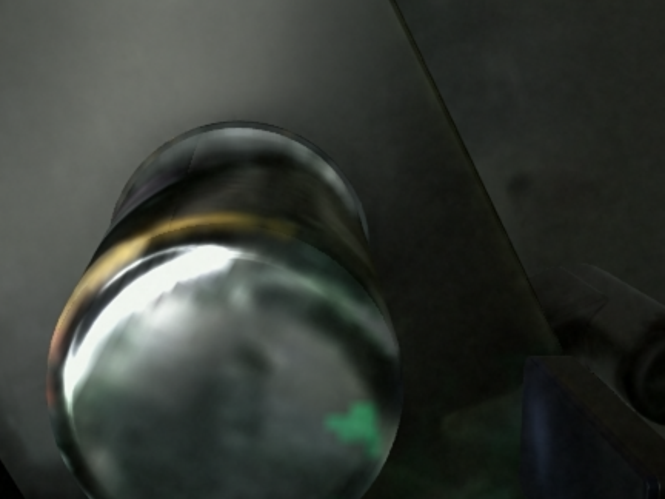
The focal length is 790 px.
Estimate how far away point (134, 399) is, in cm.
10.7
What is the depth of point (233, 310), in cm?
10.5
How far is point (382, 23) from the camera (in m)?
0.189
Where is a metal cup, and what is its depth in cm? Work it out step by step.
Location: (154, 365)
Edges: (56, 326), (392, 326)
Apparent size = 392 − 56 = 336 px
True size ≈ 4.5 cm
Distance = focal length × true size ÷ apparent size = 790 × 4.5 ÷ 336 = 10.6 cm
